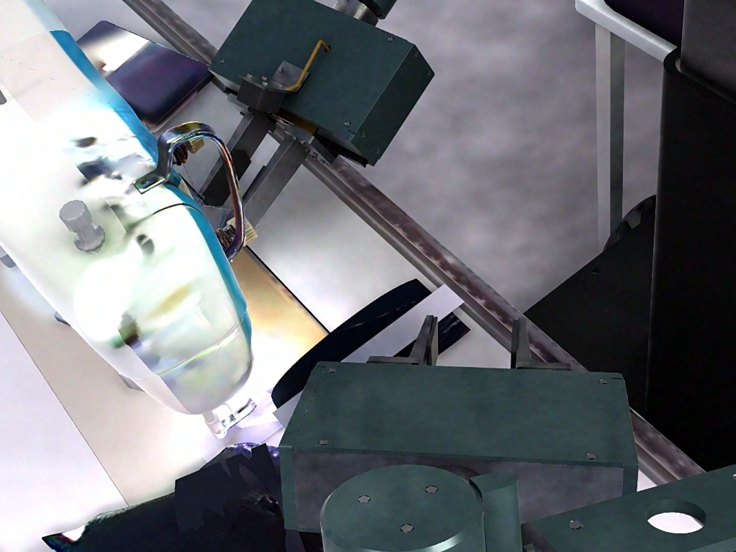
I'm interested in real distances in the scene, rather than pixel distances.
Operator: Give an estimate of the distance between pixel <546, 118> and pixel <349, 335>. Roughly is fine.
Robot: 1.22 m
Operator: Need depth of pixel <316, 470> from the camera. Roughly is fine.
Robot: 0.44 m
Operator: Which of pixel <546, 118> or pixel <115, 325> is the shorter distance from the camera?
Robot: Pixel <115, 325>
Operator: How far is pixel <490, 188> from me, looking through this camera? Roughly is fine.
Robot: 1.77 m
Operator: What's the depth of pixel <349, 335> in this frame? Roughly is fine.
Robot: 0.72 m
Operator: Please tell me the depth of pixel <521, 379> as seen from the camera. Roughly is fine.
Robot: 0.49 m
Operator: how far apart pixel <521, 379> and pixel <316, 470>
Roughly is fine.
Robot: 0.11 m
Operator: What distance separates pixel <16, 24> from the camera? Roughly is fine.
Robot: 0.65 m
